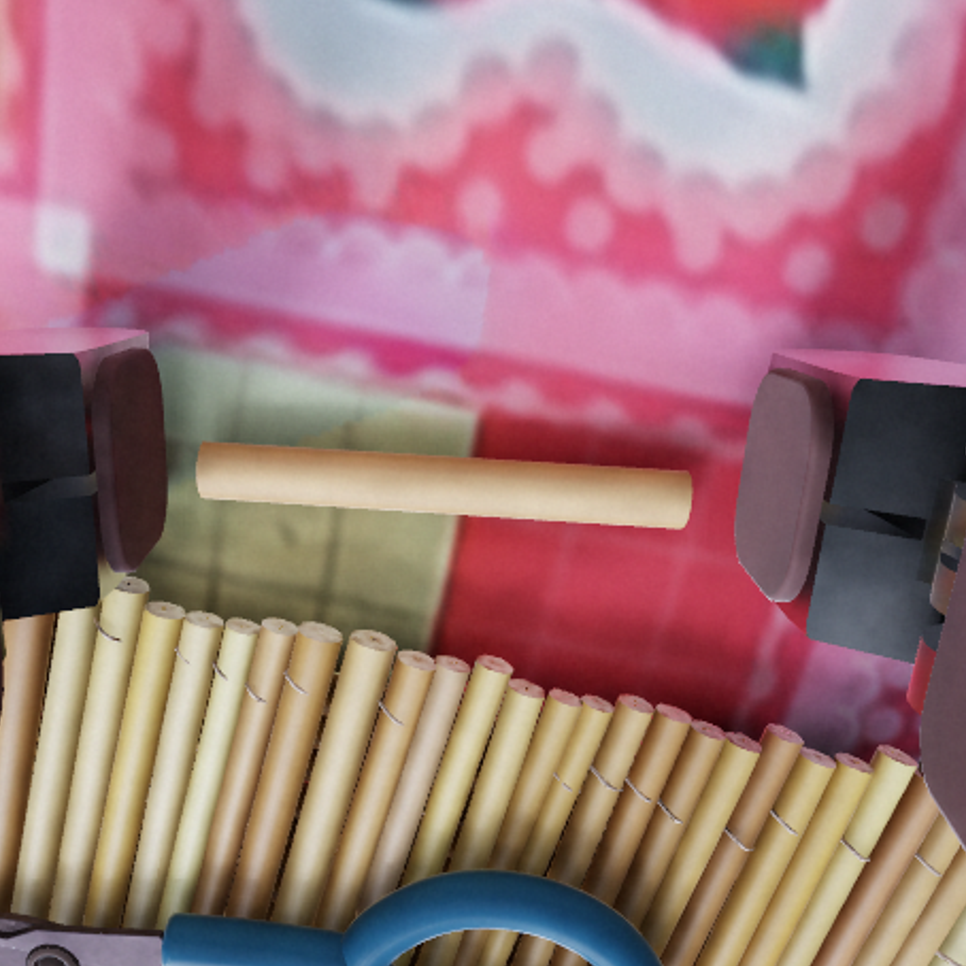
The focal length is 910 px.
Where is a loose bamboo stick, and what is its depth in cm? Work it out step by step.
Location: (320, 467)
Edges: (195, 469), (691, 500)
Apparent size = sqrt((691 - 195)^2 + (500 - 469)^2) = 497 px
Physical size ≈ 8.2 cm
Depth = focal length * physical size / apparent size = 910 * 8.2 / 497 = 15.0 cm
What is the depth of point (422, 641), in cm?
17.2
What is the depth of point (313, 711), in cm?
16.2
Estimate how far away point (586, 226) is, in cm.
14.6
